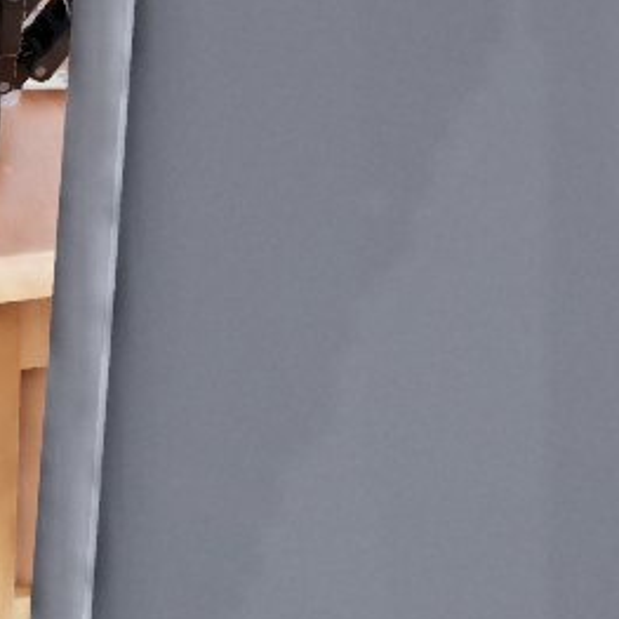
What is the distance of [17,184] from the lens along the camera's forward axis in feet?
9.195

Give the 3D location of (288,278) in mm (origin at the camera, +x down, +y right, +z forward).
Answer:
(-12, -9, 2318)

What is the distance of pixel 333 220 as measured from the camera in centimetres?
231.1

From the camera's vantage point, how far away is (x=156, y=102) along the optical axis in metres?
2.310

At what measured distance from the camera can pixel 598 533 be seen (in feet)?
7.623

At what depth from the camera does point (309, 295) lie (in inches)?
91.27

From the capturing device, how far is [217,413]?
7.653 feet

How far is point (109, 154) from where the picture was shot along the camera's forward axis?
7.520 feet

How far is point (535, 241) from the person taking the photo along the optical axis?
230.2 centimetres

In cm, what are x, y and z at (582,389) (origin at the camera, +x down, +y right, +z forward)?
(3.2, 11.0, 231.2)

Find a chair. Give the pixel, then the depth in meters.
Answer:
(549, 231), 2.301 meters

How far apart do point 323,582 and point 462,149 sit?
0.188 metres
